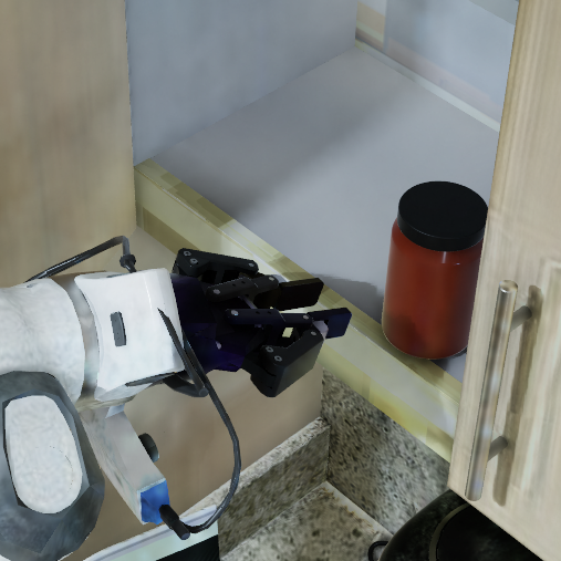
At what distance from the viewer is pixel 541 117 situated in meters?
0.924

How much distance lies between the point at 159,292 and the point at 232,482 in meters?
0.136

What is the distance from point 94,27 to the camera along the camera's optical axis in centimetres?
119.9

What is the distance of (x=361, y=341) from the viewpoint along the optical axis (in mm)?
1217

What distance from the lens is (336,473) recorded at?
1918 millimetres

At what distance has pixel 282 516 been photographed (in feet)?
6.249

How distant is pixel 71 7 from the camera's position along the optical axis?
1.154 meters

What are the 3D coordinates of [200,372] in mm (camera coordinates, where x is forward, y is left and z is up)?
(967, 49, -57)

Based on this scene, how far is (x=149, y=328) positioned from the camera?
93.3 centimetres

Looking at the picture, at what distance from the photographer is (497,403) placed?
3.447 ft

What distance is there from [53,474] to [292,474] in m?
0.991

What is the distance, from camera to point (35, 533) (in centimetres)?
88.8

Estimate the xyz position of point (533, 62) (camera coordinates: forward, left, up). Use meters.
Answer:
(0.907, -0.147, 0.127)

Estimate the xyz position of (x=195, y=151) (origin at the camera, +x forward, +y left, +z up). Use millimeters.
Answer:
(1373, 75, 114)
